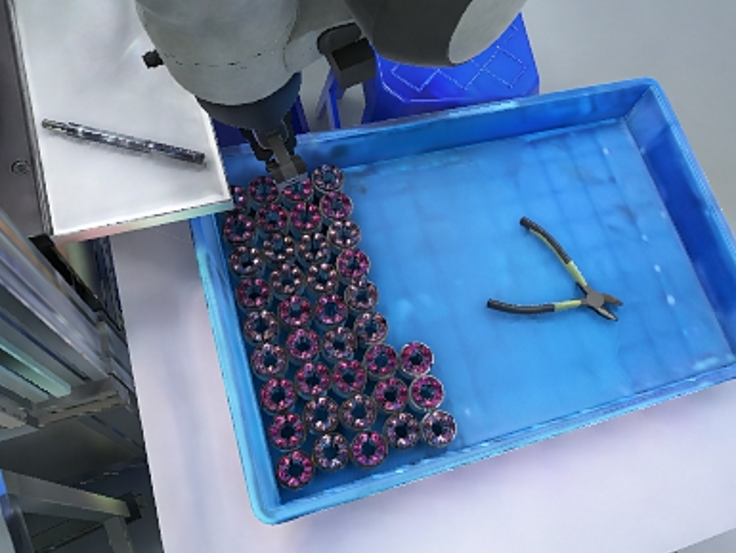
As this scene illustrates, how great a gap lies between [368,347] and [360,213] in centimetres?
15.9

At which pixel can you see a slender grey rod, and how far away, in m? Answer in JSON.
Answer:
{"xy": [132, 144], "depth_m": 0.631}

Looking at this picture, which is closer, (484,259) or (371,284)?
(371,284)

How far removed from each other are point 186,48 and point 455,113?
17.10 inches

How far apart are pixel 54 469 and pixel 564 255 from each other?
2.758 feet

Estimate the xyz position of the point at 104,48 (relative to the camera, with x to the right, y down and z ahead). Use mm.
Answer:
(-248, -216, 678)

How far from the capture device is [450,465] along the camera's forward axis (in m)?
0.618

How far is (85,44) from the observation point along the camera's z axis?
677 mm

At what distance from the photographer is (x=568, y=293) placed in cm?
75.8

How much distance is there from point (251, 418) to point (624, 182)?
52.1cm

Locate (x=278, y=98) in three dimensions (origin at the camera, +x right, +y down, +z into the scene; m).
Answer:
(-0.057, -0.116, 0.454)

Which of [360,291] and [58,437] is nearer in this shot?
[360,291]

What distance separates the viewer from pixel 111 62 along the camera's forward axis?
673 mm

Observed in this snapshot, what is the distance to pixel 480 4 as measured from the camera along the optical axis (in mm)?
308

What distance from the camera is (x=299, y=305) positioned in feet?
2.330

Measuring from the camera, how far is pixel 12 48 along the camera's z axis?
651 mm

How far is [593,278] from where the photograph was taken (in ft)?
2.519

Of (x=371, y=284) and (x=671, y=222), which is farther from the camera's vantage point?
(x=671, y=222)
